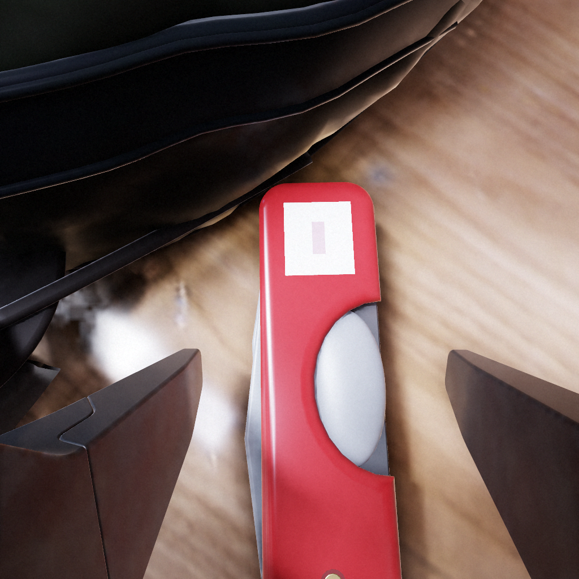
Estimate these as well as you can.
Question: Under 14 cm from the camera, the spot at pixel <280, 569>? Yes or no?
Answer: Yes.

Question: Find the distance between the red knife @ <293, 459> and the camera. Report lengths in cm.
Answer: 10.2 cm.

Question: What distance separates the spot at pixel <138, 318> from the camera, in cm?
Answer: 13.3 cm.

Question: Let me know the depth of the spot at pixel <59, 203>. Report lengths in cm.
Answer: 10.1 cm.

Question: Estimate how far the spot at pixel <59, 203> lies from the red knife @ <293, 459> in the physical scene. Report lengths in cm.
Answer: 7.9 cm.

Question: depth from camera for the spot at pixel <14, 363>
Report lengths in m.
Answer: 0.104 m.

